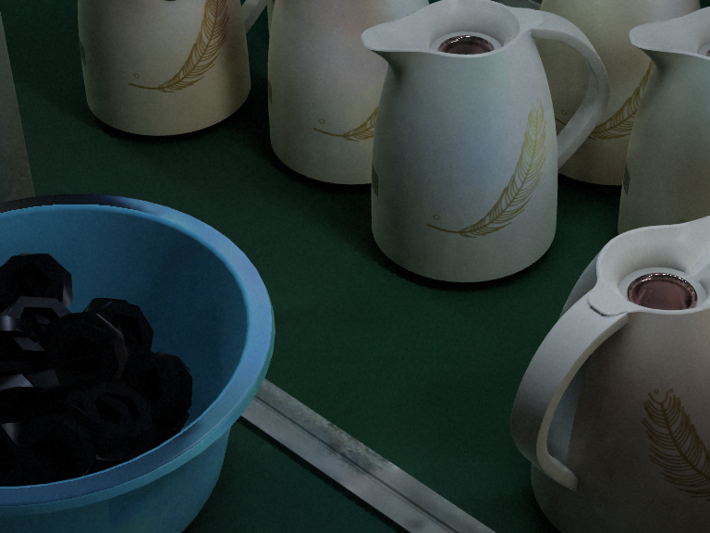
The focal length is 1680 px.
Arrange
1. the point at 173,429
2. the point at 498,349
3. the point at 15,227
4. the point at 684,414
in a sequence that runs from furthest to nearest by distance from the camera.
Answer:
the point at 498,349, the point at 15,227, the point at 173,429, the point at 684,414

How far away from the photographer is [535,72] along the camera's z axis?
1259 millimetres

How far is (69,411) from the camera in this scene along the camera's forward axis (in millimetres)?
1033

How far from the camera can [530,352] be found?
1272mm

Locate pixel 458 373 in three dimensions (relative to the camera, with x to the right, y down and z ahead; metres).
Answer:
(0.077, 0.080, 1.256)

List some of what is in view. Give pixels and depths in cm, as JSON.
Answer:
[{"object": "white kettle", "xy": [497, 188], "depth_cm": 126.9}]

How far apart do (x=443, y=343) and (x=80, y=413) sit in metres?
0.34

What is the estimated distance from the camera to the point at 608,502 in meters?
1.07

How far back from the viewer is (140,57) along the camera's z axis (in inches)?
56.64

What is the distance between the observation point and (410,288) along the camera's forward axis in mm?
1333

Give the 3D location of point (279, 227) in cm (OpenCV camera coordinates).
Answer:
(-6.3, -3.3, 139.8)

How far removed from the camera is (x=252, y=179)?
1450 millimetres

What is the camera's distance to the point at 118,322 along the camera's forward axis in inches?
44.97

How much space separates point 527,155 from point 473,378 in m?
0.17

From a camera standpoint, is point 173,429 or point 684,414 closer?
point 684,414

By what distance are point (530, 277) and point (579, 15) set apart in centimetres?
21.3

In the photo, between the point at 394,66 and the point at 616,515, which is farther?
the point at 394,66

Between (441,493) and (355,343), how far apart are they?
167 mm
